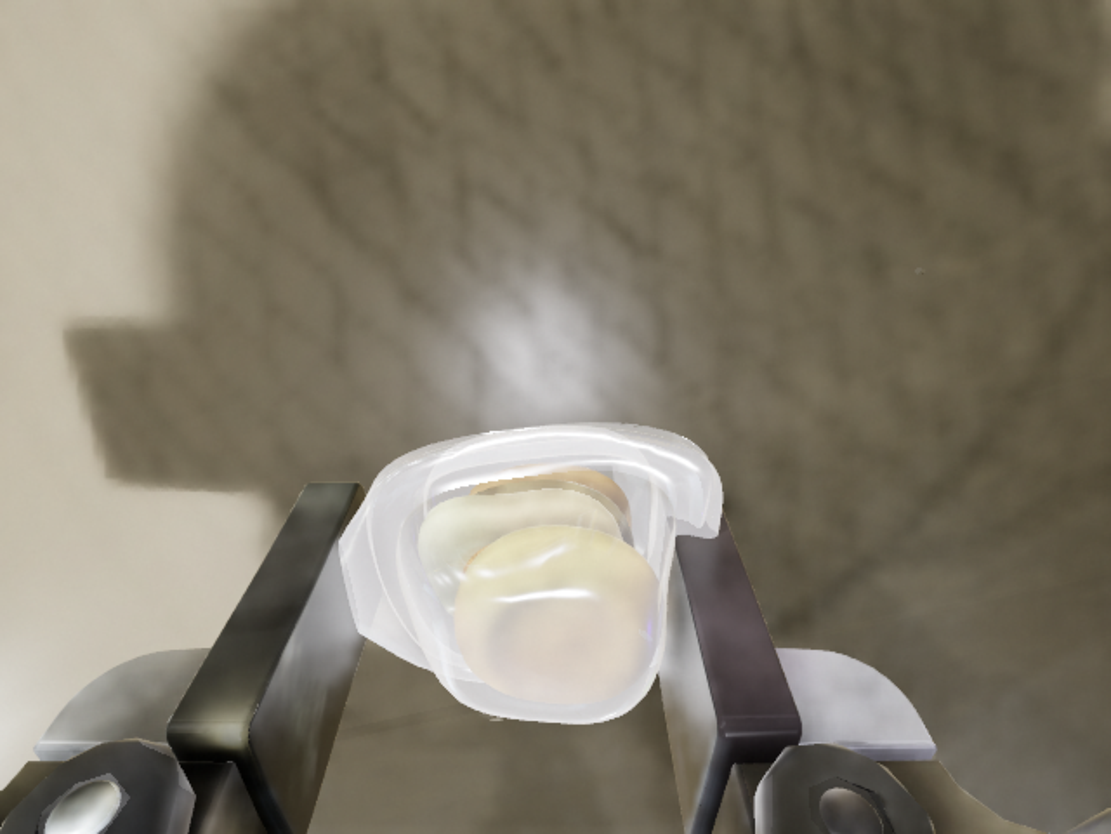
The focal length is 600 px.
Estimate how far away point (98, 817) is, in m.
0.042
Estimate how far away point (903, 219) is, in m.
0.098
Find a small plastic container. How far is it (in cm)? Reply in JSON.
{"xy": [530, 544], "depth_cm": 6.2}
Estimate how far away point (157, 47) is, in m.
0.088
